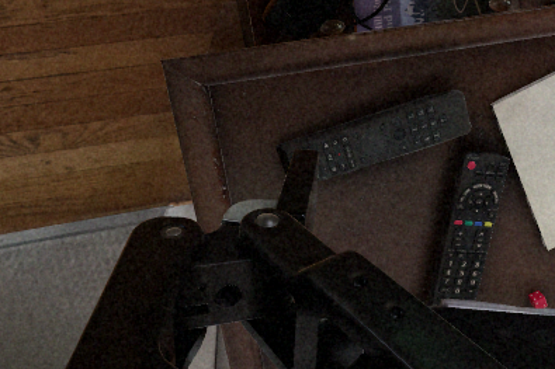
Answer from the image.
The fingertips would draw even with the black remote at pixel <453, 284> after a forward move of 12.3 inches.
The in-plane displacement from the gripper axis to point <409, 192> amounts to 0.8 inches to the right and 7.7 inches down.
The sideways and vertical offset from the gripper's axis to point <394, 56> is 0.1 inches to the left and 1.9 inches down.
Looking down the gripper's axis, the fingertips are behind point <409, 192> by 13.2 inches.
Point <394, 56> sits 13.0 inches from the gripper's fingertips.
